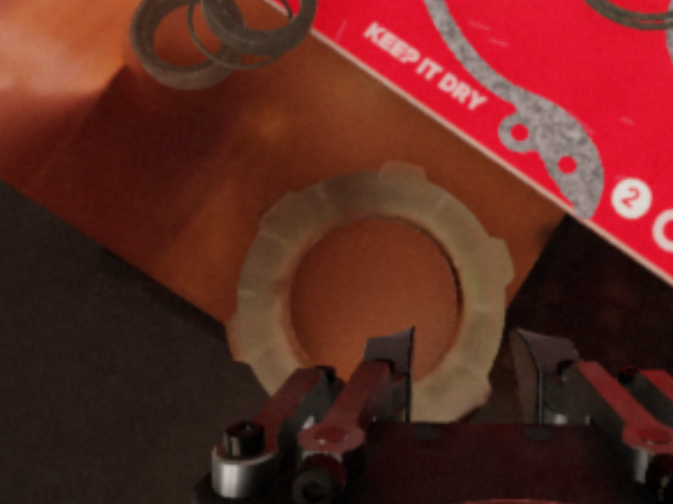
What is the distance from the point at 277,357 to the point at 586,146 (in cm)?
13.1

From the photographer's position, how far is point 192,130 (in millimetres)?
286

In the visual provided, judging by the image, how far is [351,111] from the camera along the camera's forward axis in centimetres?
28.0

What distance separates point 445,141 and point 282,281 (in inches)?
3.03

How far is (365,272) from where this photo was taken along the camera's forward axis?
10.57 inches

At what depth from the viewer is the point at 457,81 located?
10.76 inches

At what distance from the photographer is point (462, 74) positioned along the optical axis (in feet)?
0.897

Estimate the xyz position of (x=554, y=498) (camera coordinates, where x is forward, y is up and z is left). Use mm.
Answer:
(115, -37, -33)

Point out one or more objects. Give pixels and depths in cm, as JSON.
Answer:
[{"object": "clutch friction plate", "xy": [478, 268], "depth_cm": 26.0}]

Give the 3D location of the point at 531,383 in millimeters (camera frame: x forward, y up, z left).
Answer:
(184, -32, -48)

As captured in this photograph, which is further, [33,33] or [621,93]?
[33,33]

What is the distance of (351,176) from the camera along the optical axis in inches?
10.68

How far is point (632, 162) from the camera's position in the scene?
0.260 metres

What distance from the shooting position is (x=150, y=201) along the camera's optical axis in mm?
282

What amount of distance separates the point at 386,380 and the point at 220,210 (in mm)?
139

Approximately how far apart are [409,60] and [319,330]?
0.338 feet

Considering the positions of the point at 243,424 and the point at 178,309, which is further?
the point at 178,309

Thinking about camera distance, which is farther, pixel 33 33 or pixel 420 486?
pixel 33 33
